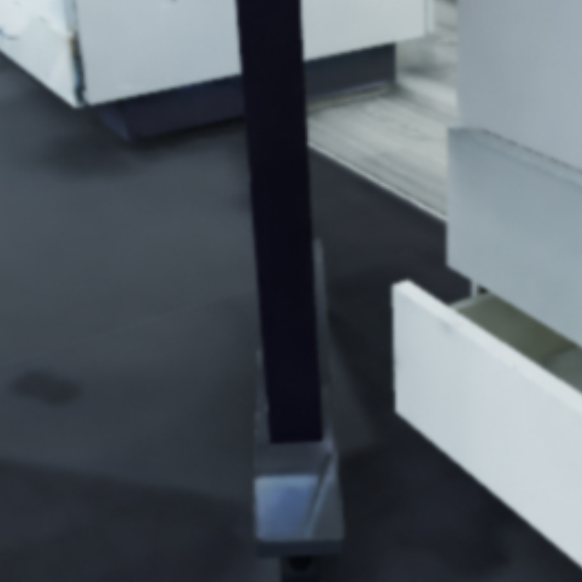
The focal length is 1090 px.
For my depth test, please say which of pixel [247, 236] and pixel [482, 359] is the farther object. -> Pixel [247, 236]
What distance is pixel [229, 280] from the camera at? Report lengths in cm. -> 162cm
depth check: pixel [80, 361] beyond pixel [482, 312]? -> Yes
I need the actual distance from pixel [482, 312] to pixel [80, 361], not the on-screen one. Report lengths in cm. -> 61cm
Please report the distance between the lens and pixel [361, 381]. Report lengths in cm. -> 135cm
